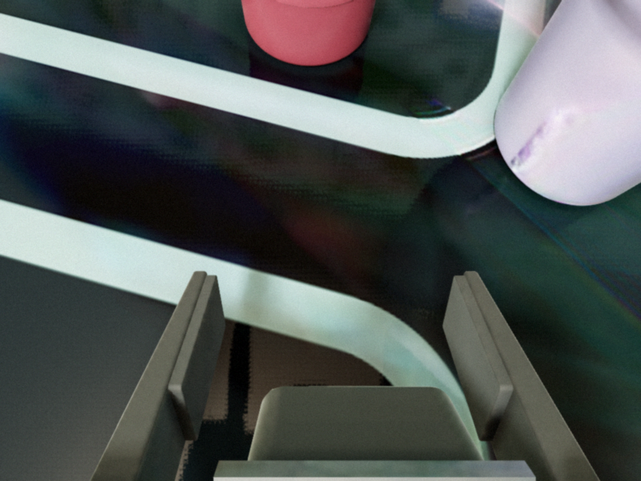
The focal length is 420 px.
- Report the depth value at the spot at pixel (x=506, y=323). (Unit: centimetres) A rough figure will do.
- 11 cm
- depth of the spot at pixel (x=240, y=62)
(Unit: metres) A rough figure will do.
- 0.21 m
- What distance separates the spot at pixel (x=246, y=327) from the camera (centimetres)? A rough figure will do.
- 17 cm
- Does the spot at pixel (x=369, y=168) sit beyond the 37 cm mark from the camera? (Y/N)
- N
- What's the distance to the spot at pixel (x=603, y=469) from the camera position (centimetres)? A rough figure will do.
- 16 cm
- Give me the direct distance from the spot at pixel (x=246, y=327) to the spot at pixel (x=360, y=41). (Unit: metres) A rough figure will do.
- 0.15 m
